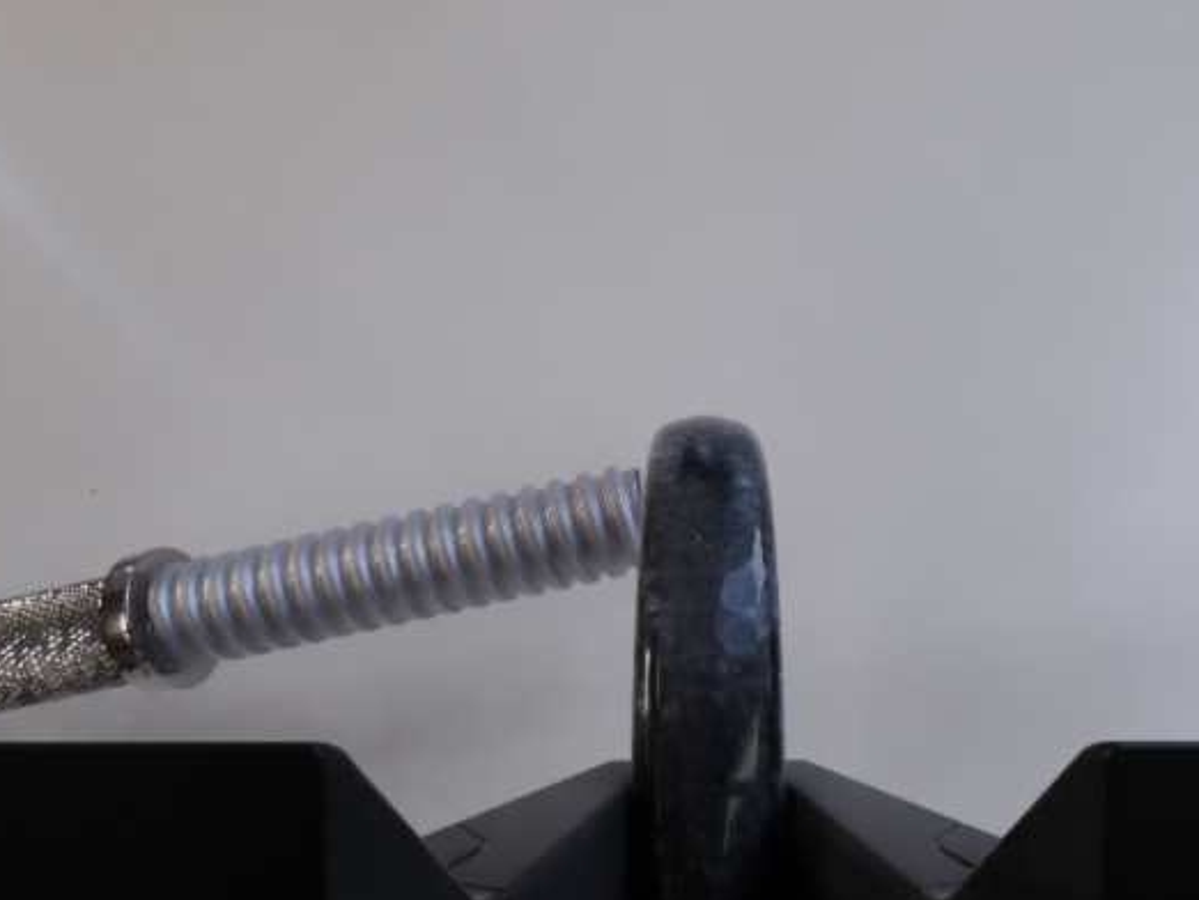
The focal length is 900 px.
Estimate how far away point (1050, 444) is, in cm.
25.6
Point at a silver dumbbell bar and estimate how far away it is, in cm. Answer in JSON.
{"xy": [86, 637], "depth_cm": 19.1}
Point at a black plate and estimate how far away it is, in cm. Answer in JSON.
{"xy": [699, 777], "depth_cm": 8.3}
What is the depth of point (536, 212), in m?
0.329
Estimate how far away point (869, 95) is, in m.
0.339
